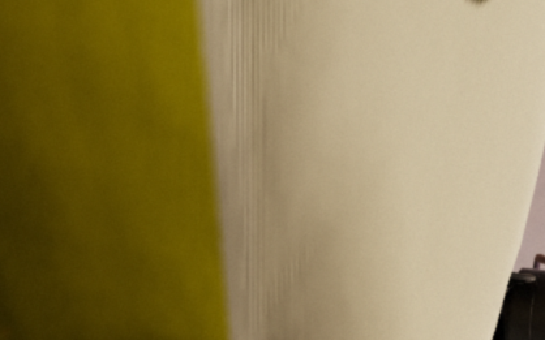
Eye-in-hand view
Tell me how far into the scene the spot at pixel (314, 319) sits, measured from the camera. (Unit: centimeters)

7 centimeters

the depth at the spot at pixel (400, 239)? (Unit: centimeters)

8 centimeters

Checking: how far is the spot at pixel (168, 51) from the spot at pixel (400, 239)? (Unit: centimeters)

4 centimeters

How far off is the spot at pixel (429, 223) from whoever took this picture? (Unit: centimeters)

9 centimeters

